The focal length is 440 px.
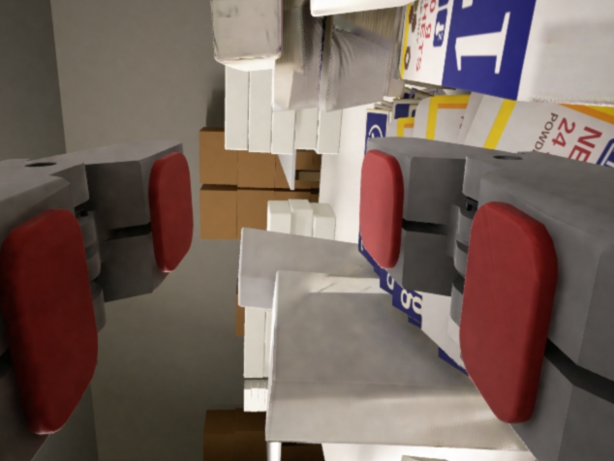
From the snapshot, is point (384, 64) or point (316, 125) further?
point (316, 125)

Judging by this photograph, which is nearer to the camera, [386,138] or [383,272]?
[386,138]

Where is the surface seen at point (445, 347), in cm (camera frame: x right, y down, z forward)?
(10.0, 8.5, 32.7)

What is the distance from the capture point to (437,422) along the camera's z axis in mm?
319

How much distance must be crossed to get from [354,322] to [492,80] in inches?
10.65

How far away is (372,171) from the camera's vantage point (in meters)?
0.125

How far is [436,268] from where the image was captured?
0.109 metres

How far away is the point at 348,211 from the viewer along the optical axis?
3.295 feet

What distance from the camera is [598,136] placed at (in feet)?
0.687

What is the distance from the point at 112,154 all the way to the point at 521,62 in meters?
0.116

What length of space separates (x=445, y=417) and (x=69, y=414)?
307 mm

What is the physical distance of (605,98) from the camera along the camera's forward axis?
0.317 feet

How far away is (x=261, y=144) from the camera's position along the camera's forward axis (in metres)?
1.084

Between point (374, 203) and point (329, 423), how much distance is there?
23.0 centimetres

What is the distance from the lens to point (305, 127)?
1.086 m

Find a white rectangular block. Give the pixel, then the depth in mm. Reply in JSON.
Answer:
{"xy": [238, 47], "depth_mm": 265}

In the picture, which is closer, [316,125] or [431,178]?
[431,178]

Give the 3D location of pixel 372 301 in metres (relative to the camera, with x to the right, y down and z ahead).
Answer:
(0.062, 0.067, 0.421)
